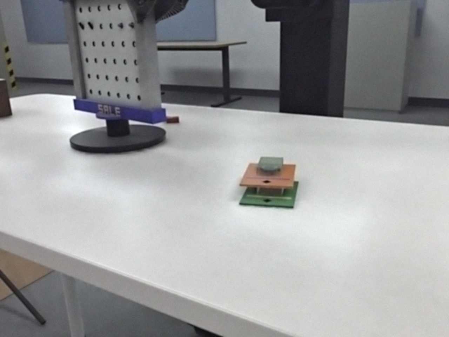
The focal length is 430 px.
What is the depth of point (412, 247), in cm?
33.9
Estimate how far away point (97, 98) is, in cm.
69.5
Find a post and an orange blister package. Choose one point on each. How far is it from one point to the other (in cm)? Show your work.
Post: pixel (78, 67), depth ≈ 69.5 cm
Orange blister package: pixel (273, 173), depth ≈ 45.6 cm
Offset in the image plane ≈ 33.4 cm
Depth offset = 69.5 - 45.6 = 23.9 cm
Distance = √(offset in the image plane² + depth offset²) = √(33.4² + 23.9²) = 41.1 cm
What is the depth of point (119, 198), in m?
0.46
